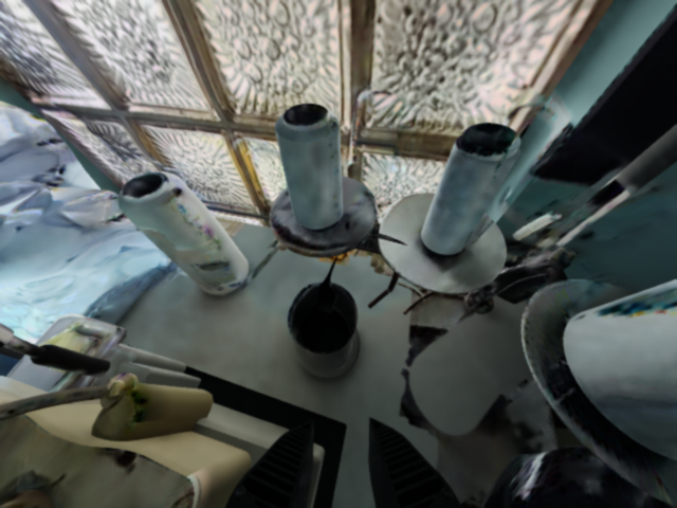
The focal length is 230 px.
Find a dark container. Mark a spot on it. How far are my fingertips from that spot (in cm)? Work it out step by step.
Where the fingertips would meet: at (341, 442), depth: about 12.3 cm
Dark container: at (335, 336), depth: about 30.1 cm
Ahead = object depth - fingertip depth = 30.1 - 12.3 = 17.8 cm
Right of the fingertips: about -0.5 cm
Down from the fingertips: about 0.6 cm
Distance = sqrt(ahead^2 + right^2 + down^2) = sqrt(17.8^2 + (-0.5)^2 + 0.6^2) = 17.8 cm
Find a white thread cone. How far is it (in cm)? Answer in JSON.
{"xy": [179, 207], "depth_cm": 21.9}
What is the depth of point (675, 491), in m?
0.111
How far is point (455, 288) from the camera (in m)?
0.198
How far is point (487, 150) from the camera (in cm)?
13.1
